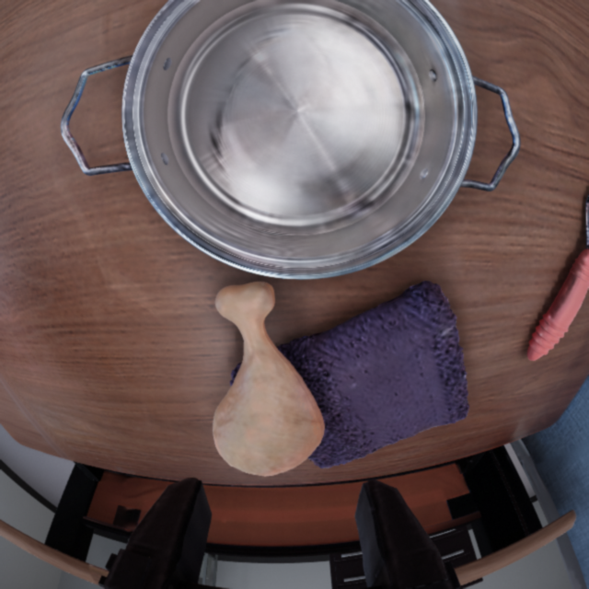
Question: Please compute the straight-line distance between the purple cloth at (419, 371) and the silver metal vessel at (272, 96). Measure in centimetres. Just the number.
Answer: 13.1

Question: Please compute the straight-line distance between the spoon at (540, 347) and the spot at (330, 437). Measure in centimetres. Just the number.
Answer: 13.9

Question: Please compute the straight-line distance between the spot at (56, 230) and the spot at (303, 355). Measure in centimetres. Just the number.
Answer: 12.8

Question: Please compute the straight-line distance between the spot at (150, 113) and the spot at (493, 82). Measure in centimetres. Just the number.
Answer: 12.9

Question: Please compute the straight-line distance between the spot at (403, 166) and the spot at (130, 103). Measure in centimetres. Just the number.
Answer: 9.3

Question: What's the distance from my viewpoint to the spot at (130, 103) (centimetres)? Just the number.
Answer: 6.2

